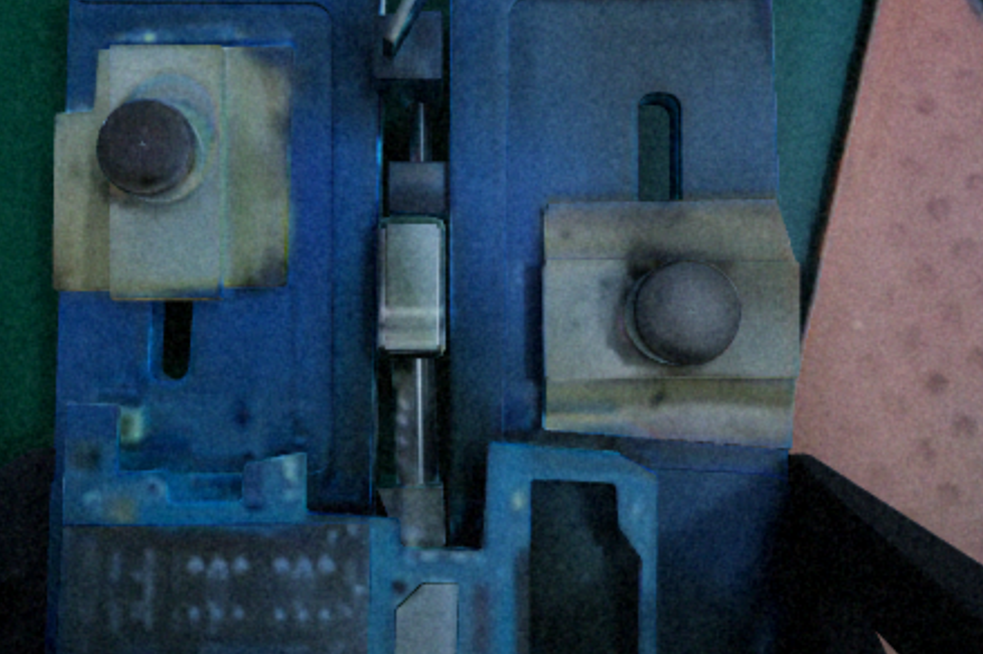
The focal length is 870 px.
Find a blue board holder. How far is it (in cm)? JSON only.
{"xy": [204, 81], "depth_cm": 10.5}
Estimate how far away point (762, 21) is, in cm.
10.8
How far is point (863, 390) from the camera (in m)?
0.127
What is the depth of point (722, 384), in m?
0.102
